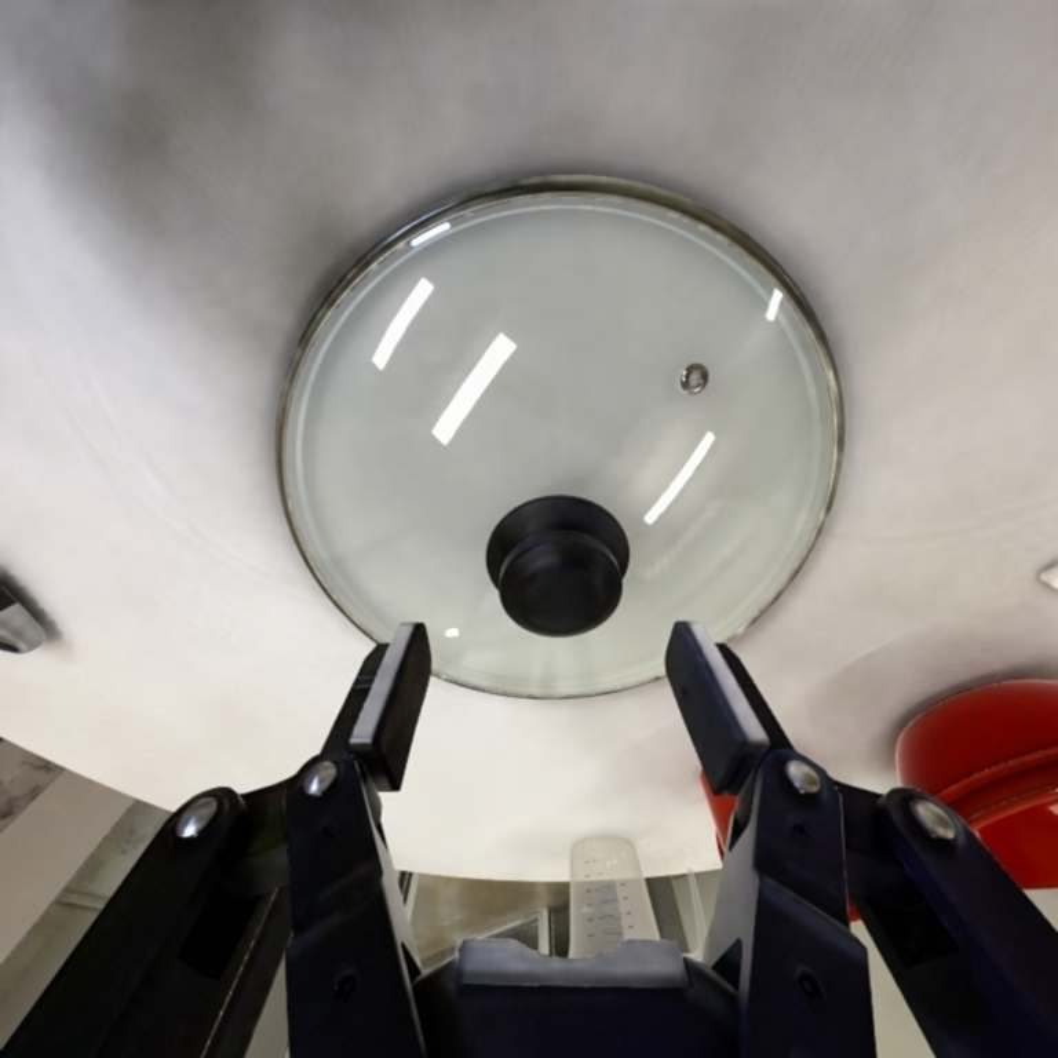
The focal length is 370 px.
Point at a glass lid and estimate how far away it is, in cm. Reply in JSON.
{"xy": [464, 378], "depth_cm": 12.6}
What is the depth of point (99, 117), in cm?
11.2
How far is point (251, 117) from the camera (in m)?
0.112
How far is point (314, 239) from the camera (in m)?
0.127
